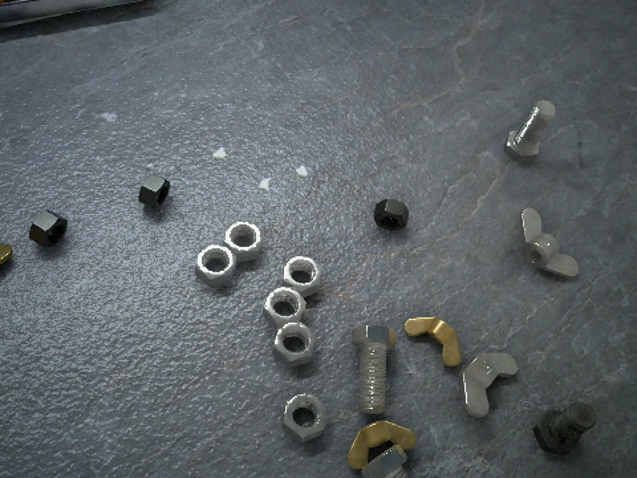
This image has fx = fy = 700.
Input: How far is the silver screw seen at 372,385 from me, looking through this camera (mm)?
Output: approx. 409 millimetres
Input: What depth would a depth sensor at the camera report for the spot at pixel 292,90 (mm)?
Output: approx. 541 millimetres
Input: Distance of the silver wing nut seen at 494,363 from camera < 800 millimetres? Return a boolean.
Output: true
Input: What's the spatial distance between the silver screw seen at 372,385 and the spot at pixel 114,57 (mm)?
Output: approx. 317 millimetres
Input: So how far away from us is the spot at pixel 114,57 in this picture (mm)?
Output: approx. 534 millimetres
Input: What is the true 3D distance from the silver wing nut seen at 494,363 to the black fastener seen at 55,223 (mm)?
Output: approx. 285 millimetres
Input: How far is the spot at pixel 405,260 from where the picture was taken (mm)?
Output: approx. 476 millimetres
